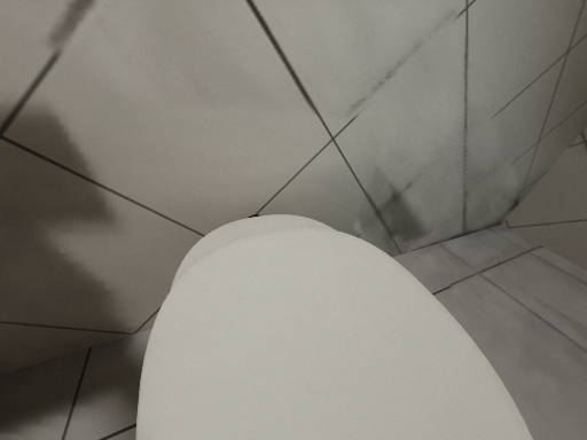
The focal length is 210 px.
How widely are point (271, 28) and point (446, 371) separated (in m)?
0.545

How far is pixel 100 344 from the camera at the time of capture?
0.576 metres

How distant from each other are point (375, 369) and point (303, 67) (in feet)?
1.605

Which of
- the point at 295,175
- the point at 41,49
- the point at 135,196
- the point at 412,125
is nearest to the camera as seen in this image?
the point at 41,49

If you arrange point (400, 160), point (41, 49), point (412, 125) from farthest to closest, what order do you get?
point (400, 160)
point (412, 125)
point (41, 49)

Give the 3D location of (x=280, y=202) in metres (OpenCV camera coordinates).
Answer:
(-0.035, -0.047, 0.547)

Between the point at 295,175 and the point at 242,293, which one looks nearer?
the point at 242,293

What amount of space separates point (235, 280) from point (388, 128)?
1.762 ft

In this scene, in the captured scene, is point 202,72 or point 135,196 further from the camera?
point 135,196

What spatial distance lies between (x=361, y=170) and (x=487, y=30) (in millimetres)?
433

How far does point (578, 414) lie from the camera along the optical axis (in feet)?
1.894

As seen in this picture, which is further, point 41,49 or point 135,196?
point 135,196

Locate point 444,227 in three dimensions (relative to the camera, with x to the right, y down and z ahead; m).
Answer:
(0.772, 0.038, 1.052)

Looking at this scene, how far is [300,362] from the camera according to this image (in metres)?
0.226

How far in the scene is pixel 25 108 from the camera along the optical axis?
0.928 ft

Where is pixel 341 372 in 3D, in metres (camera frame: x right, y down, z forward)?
(0.052, 0.166, 0.223)

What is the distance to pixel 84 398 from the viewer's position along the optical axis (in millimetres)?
486

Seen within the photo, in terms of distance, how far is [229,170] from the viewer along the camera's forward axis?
44.4 centimetres

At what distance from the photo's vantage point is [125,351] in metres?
0.570

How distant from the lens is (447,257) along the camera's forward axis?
3.470 ft

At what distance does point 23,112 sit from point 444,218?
1.317 m

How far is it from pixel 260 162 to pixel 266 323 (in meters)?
0.334

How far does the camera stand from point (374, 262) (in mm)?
364
